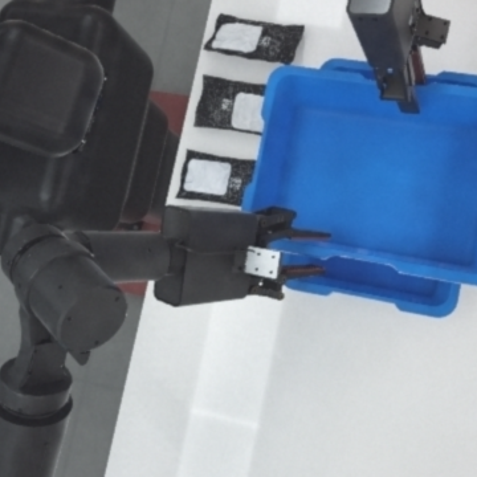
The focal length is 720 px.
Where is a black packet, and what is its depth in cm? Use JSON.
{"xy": [255, 48], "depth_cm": 104.5}
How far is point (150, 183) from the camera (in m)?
1.349
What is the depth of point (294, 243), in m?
0.855
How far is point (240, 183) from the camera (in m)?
1.033
